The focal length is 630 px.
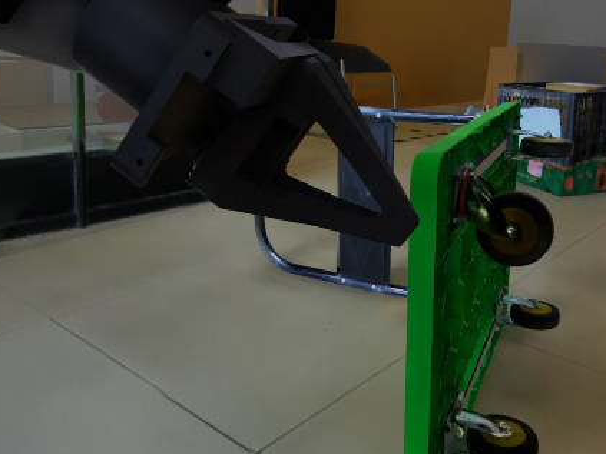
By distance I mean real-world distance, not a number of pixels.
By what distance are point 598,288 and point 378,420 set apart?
0.836m

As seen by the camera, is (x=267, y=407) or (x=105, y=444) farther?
(x=267, y=407)

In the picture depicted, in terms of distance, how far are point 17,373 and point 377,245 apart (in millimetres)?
747

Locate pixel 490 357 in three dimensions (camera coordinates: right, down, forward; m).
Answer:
(0.363, 0.251, 1.214)

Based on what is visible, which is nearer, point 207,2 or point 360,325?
point 207,2

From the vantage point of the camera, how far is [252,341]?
1.254 metres

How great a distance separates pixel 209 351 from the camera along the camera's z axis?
121.3 centimetres

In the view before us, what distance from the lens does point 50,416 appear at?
1.017m

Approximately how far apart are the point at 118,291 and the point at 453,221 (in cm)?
92.9

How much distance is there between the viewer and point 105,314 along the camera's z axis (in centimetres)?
134.5

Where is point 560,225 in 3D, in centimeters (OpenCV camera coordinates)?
(86.1, -0.4, 205.5)

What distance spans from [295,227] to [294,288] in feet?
1.503

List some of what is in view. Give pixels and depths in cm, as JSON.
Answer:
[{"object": "caster", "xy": [505, 221], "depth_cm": 74.9}, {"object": "green platform cart", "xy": [439, 401], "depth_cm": 78.9}]

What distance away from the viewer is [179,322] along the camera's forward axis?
1318mm

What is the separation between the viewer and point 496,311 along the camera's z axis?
1.202 metres

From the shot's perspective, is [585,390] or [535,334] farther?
[535,334]

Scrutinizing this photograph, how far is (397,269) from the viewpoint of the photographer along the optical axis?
5.351ft

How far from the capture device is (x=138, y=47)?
23.0 centimetres
